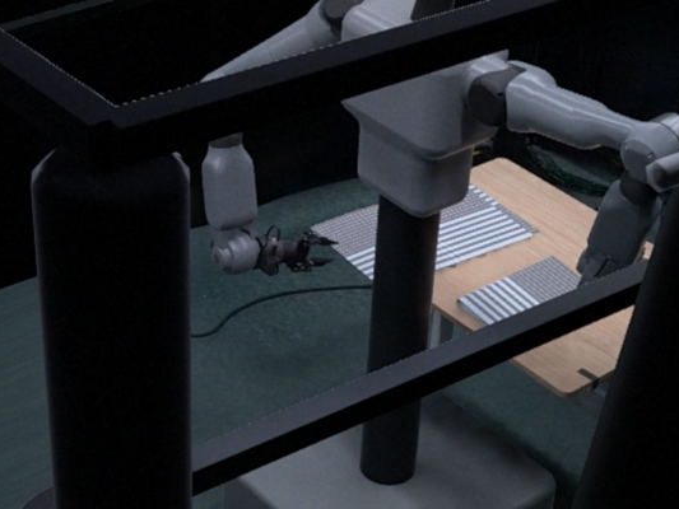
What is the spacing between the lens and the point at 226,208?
326.2cm

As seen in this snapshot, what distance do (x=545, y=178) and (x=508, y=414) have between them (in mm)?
1264

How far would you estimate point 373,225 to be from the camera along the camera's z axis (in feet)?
12.126

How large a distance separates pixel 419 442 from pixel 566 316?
5.883ft

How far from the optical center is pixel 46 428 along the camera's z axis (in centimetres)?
397.7

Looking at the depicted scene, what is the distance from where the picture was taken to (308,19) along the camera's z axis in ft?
10.129

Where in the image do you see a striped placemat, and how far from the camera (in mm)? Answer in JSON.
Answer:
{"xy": [533, 232], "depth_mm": 3717}

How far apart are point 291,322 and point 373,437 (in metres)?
1.055

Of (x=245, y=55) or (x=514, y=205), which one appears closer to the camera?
(x=245, y=55)

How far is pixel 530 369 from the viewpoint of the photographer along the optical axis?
10.703ft

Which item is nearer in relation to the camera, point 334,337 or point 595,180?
point 334,337

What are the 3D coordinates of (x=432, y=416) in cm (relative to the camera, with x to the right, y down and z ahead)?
(22.3, 39.0, 368.0)

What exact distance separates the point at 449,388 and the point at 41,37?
58.32 inches

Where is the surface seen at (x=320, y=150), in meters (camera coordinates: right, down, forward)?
(-0.062, -0.338, 4.997)

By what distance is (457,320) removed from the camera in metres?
3.403

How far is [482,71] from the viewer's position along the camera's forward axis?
280.1 centimetres

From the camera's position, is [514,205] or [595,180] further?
[595,180]

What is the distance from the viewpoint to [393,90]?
9.498ft
